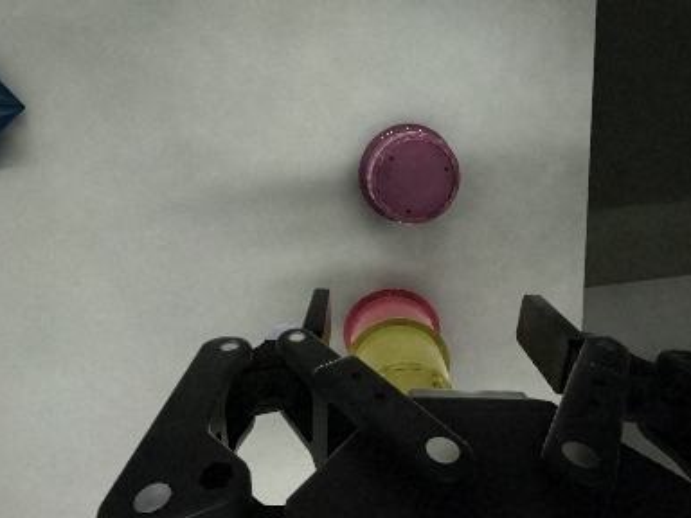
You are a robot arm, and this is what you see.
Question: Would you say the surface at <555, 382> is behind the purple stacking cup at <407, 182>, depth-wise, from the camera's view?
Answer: No.

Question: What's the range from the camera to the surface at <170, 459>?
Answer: About 7.3 centimetres.

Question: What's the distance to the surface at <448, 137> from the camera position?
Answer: About 24.1 centimetres.

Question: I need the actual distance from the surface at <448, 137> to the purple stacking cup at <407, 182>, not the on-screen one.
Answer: About 5.9 centimetres.

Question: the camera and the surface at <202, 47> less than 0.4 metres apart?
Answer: Yes.

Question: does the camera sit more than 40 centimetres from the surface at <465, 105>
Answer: No.

